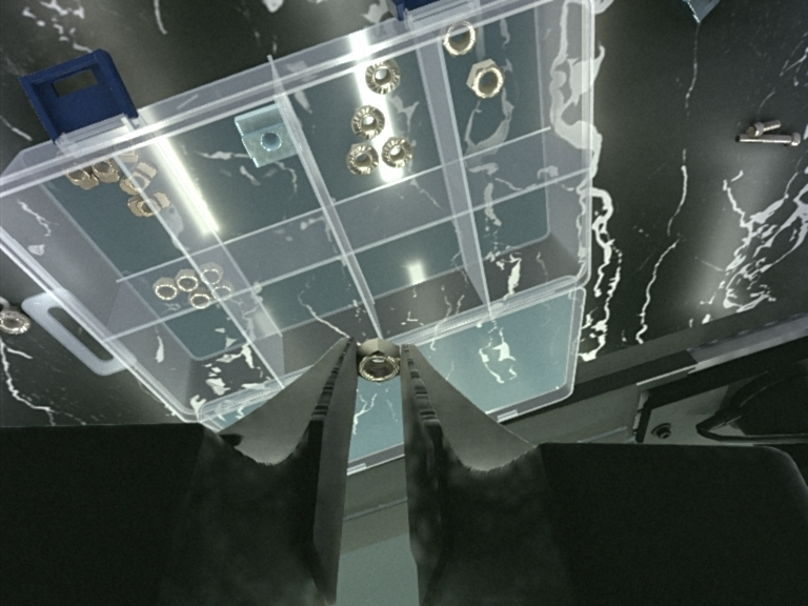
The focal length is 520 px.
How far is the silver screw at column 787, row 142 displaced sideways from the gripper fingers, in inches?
right: 7.9 inches

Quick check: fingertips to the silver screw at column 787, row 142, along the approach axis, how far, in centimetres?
14.1 centimetres

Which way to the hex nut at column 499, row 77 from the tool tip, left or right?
right

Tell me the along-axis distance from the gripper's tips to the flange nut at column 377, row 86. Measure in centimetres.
9.9 centimetres

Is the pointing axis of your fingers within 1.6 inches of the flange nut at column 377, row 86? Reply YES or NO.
YES

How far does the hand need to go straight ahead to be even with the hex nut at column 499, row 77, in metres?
0.109 metres

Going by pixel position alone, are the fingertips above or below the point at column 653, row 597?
above

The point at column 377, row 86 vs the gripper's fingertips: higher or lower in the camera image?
higher

